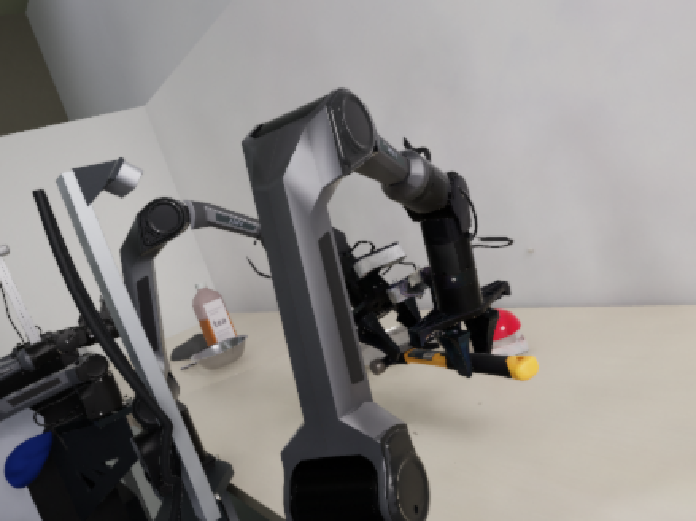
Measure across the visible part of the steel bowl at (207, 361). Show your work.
Actual size ≈ 13.5 cm
Opposite edges: (198, 363), (244, 345)
Size in the image = √((244 - 198)² + (363 - 345)²) = 49 px
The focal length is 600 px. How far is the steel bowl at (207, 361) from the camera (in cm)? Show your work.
Distance from the camera = focal length · actual size / size in the image = 600 · 13.5 / 49 = 165.3 cm
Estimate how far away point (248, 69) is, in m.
1.862
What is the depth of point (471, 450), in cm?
77.6
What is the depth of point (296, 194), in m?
0.447
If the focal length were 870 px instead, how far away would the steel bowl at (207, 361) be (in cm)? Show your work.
Distance from the camera = focal length · actual size / size in the image = 870 · 13.5 / 49 = 239.7 cm
